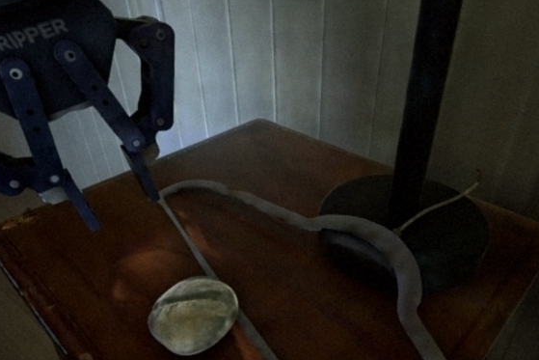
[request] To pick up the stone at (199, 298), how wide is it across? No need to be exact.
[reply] It's about 6 centimetres across.
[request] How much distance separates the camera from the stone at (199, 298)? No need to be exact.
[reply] Looks like 28 centimetres.
